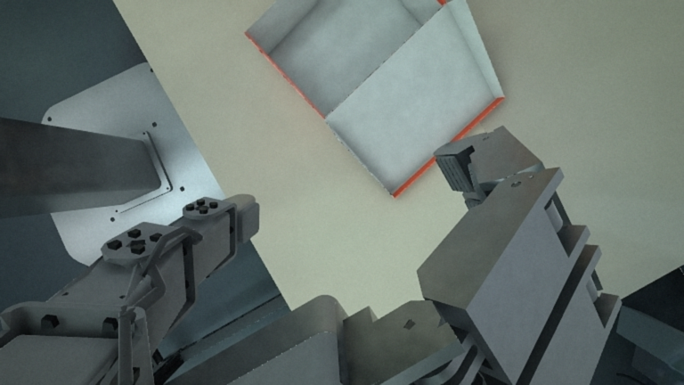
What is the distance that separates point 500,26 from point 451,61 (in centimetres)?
12.0

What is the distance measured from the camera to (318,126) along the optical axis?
0.50 metres

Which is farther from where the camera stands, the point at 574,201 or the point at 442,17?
the point at 574,201

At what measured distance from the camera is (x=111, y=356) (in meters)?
0.08

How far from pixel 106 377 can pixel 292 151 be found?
1.449 feet

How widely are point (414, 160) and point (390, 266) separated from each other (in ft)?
0.56

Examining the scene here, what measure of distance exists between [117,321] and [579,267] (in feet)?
0.44

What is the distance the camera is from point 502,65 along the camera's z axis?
0.47 metres

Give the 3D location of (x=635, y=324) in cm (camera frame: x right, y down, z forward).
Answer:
(103.0, 46.4, 110.5)

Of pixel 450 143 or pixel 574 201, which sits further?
pixel 574 201

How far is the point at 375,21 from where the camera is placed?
1.570 feet

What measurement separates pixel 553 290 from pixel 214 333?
1280 millimetres

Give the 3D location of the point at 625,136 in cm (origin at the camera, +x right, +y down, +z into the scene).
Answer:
(42.0, -8.2, 46.6)

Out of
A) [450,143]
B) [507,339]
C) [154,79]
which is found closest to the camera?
[507,339]

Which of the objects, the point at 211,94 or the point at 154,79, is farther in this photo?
the point at 154,79

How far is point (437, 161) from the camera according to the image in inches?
6.36

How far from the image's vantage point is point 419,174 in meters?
0.47

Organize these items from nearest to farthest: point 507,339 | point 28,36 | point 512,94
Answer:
point 507,339 < point 512,94 < point 28,36

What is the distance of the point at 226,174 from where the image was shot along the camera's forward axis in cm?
51.0

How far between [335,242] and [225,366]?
420 millimetres

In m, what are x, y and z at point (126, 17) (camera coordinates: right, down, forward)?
(-0.347, -0.282, 0.508)

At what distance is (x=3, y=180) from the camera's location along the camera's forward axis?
47.5cm

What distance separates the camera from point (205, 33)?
19.71 inches
